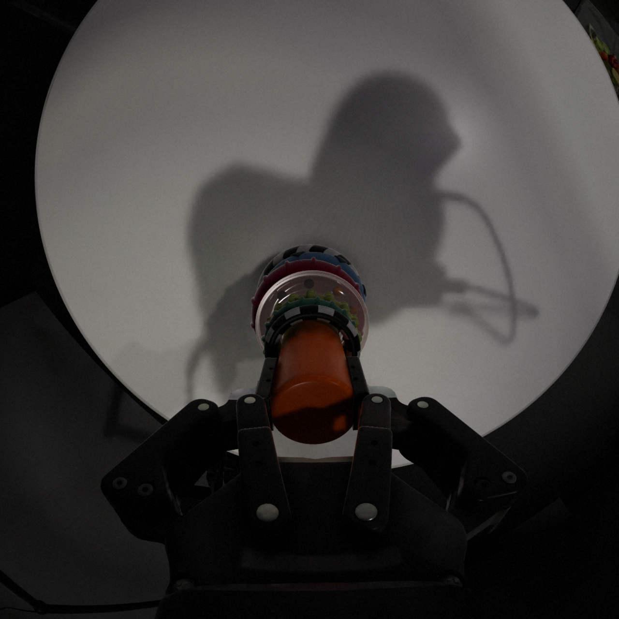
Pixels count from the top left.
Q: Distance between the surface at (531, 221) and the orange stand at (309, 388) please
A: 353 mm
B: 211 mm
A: A
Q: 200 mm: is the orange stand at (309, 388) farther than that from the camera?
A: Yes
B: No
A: B
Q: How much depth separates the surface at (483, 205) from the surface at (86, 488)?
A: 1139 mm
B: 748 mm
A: B
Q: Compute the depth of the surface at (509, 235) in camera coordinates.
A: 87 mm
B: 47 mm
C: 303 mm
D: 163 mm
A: C
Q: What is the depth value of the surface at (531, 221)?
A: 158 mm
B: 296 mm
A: B
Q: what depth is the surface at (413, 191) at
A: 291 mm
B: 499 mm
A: A
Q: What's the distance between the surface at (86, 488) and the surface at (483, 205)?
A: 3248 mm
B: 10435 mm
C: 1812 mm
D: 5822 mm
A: C
